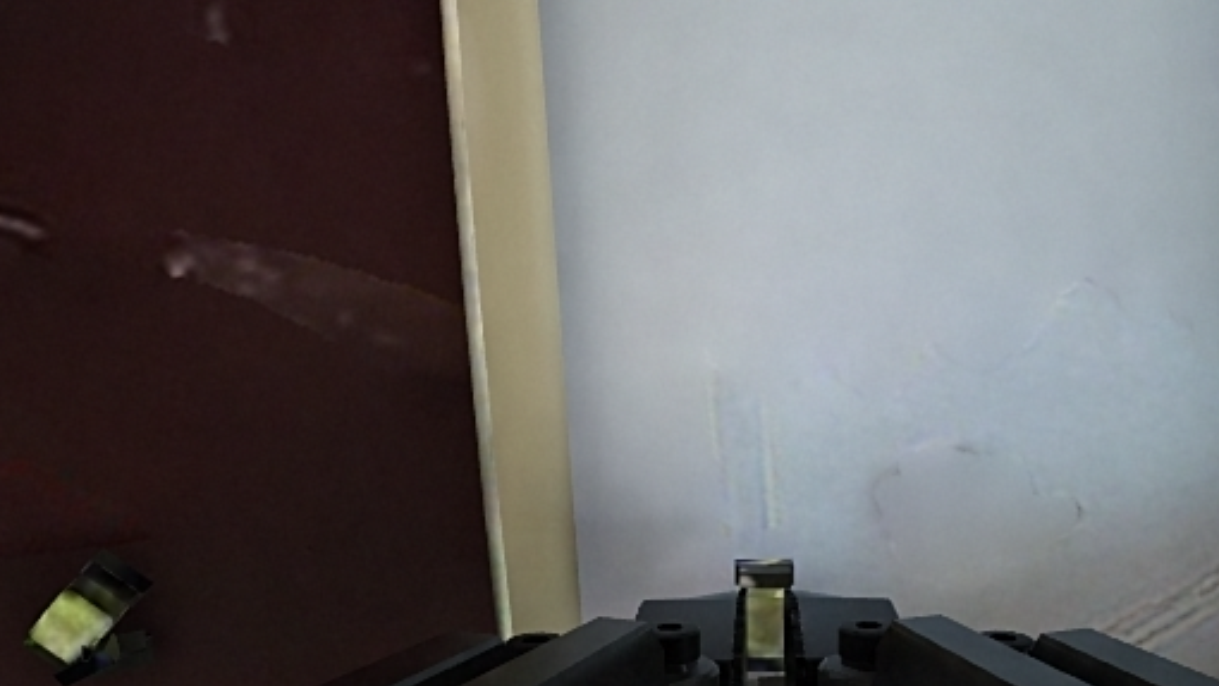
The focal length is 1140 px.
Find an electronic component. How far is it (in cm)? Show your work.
Position in the image: (106, 596)
Edge pixels: (60, 592), (142, 664)
Size in the image = √((142 - 60)² + (664 - 592)²) = 109 px
Physical size ≈ 1.8 cm
Distance = focal length · physical size / size in the image = 1140 · 1.8 / 109 = 18.8 cm
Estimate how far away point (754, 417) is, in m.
0.19
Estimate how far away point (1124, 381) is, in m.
0.19
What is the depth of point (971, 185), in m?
0.19
